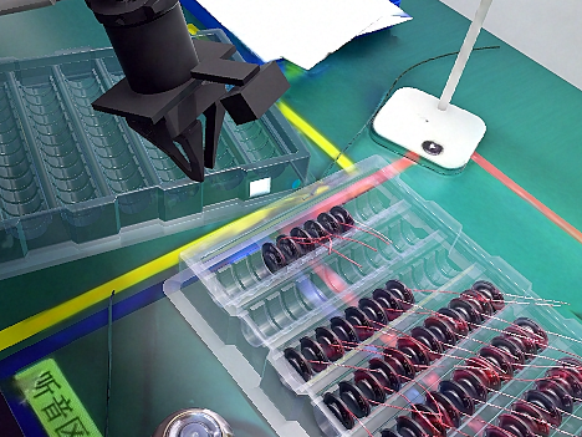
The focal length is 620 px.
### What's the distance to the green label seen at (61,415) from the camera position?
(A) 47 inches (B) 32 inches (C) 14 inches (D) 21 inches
D

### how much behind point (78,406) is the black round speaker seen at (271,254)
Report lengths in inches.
4 inches

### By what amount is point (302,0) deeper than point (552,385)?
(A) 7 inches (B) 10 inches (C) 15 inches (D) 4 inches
C

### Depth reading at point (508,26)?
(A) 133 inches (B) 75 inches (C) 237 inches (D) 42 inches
D

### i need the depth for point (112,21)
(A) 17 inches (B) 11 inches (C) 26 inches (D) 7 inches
A

